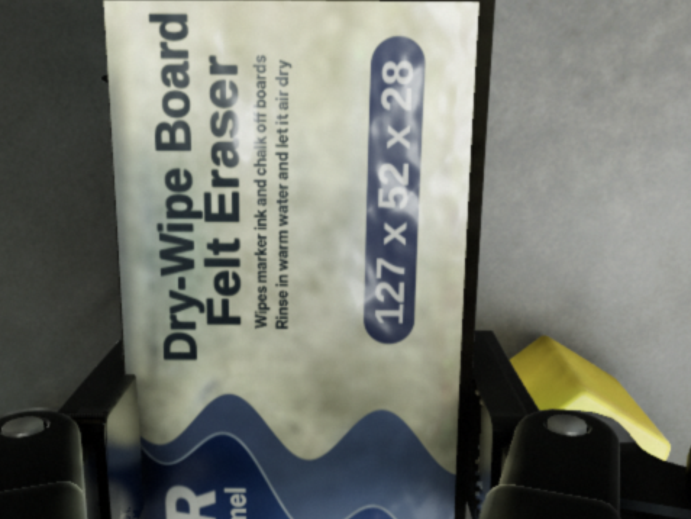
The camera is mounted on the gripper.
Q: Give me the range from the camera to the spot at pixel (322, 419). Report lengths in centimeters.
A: 11.5
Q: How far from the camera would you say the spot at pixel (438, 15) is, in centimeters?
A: 10.1
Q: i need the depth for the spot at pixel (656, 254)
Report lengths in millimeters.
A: 215
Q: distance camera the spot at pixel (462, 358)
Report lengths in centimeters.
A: 11.3
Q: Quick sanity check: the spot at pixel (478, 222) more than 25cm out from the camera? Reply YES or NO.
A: NO.
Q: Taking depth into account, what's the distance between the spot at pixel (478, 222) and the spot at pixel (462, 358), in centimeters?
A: 2.0
